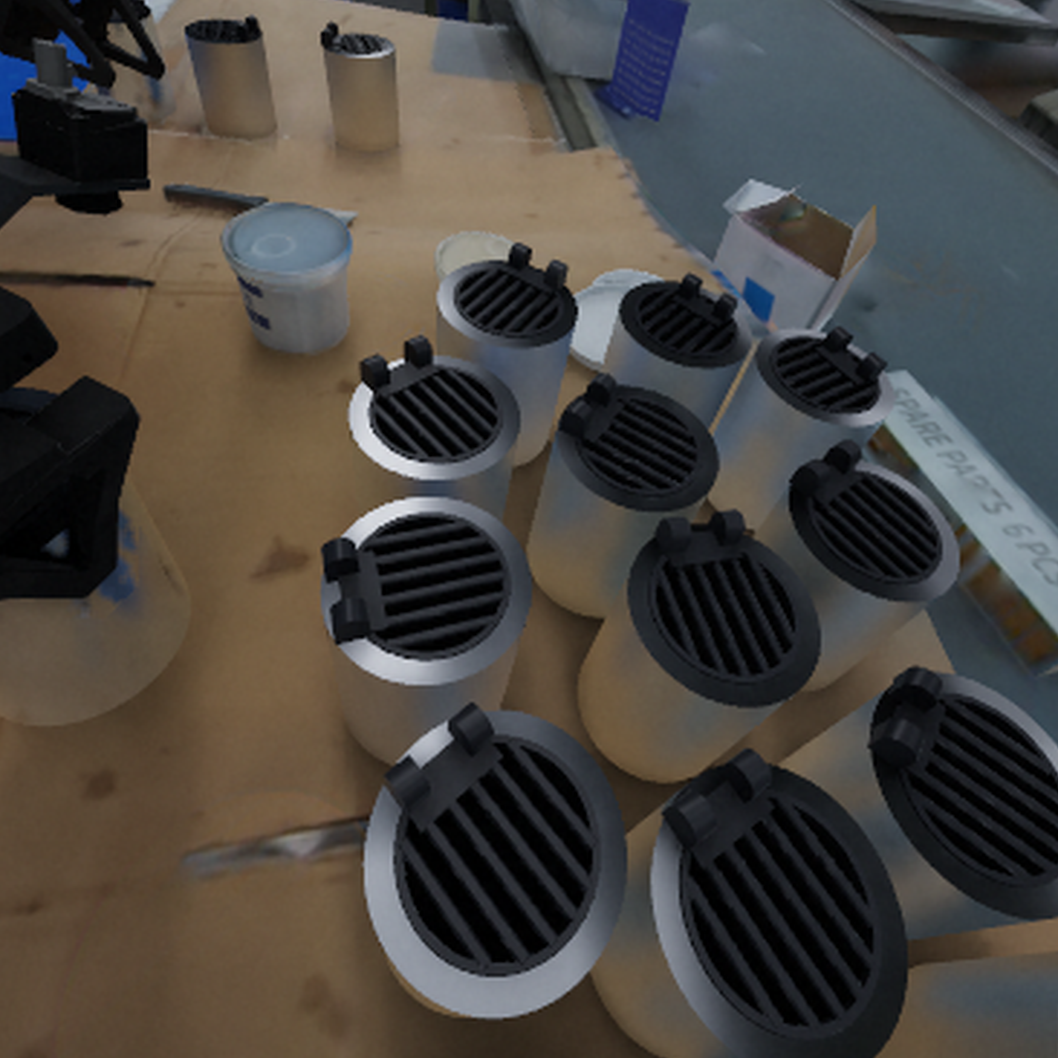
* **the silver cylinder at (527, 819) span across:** 3.2 inches
